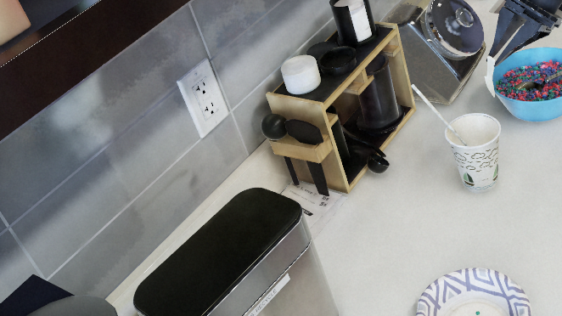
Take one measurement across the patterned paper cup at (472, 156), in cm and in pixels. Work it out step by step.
Actual size ≈ 13.2 cm
Opposite edges: (472, 113), (472, 192)
Size in pixels = 192 - 113 = 79 px
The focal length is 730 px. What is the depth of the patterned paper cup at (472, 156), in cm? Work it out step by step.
Distance from the camera = focal length * actual size / size in pixels = 730 * 13.2 / 79 = 122.0 cm
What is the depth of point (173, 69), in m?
1.108
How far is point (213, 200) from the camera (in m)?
1.206
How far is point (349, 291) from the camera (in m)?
1.113
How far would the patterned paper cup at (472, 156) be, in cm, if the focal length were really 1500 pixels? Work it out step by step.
Distance from the camera = focal length * actual size / size in pixels = 1500 * 13.2 / 79 = 250.6 cm
